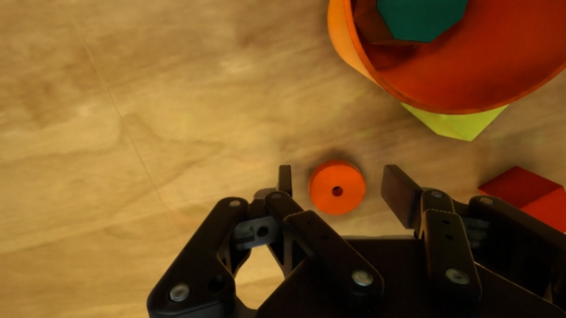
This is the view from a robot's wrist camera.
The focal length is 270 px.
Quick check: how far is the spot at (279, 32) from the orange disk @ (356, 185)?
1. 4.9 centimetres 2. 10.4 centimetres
2
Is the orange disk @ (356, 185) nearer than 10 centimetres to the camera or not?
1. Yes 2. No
2
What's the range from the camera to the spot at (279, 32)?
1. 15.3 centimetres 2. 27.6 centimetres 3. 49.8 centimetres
1
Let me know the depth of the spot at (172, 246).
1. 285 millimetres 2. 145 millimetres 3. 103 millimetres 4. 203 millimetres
4
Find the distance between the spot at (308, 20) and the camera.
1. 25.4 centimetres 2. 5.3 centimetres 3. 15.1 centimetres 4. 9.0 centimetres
3
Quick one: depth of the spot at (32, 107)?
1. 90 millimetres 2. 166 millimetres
2
